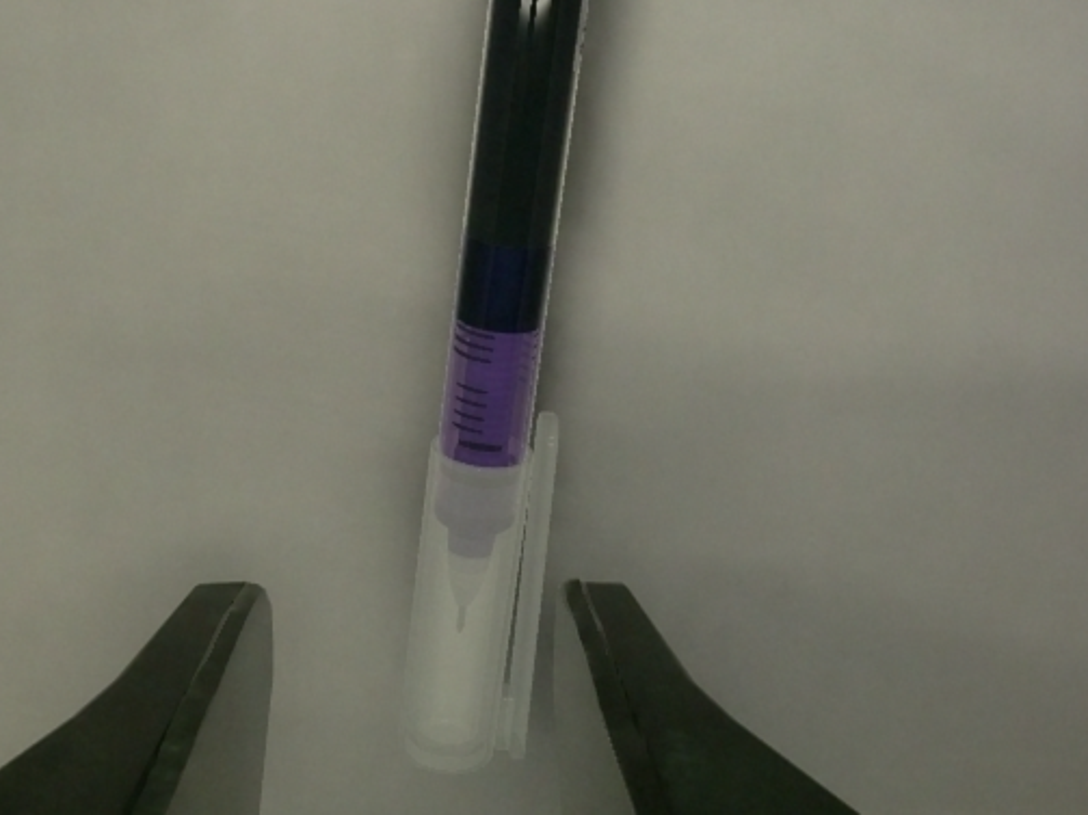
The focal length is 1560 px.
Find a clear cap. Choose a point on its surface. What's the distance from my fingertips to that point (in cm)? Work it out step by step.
Where the fingertips would meet: pixel (419, 717), depth ≈ 16.0 cm
Clear cap: pixel (455, 589), depth ≈ 17.8 cm
Ahead = object depth - fingertip depth = 17.8 - 16.0 = 1.8 cm
Right of the fingertips ≈ 0.4 cm
Down from the fingertips ≈ -1.0 cm
Total distance = sqrt(ahead^2 + right^2 + down^2) = sqrt(1.8^2 + 0.4^2 + (-1.0)^2) = 2.1 cm
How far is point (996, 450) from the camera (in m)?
0.18
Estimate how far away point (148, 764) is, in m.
0.12
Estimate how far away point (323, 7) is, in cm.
17.0
